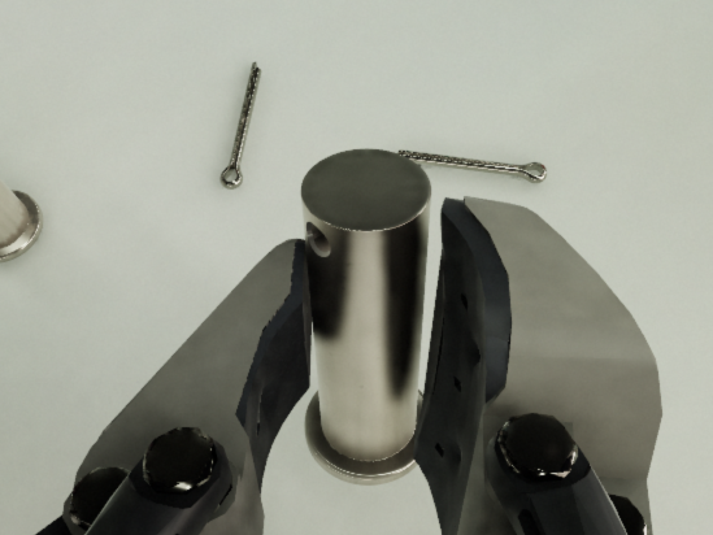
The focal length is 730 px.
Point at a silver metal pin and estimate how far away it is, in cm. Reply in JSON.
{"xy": [365, 314], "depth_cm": 11.3}
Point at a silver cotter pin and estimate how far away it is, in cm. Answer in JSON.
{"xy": [251, 99], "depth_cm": 26.5}
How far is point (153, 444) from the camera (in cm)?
7.9
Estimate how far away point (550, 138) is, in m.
0.261
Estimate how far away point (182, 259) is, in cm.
24.0
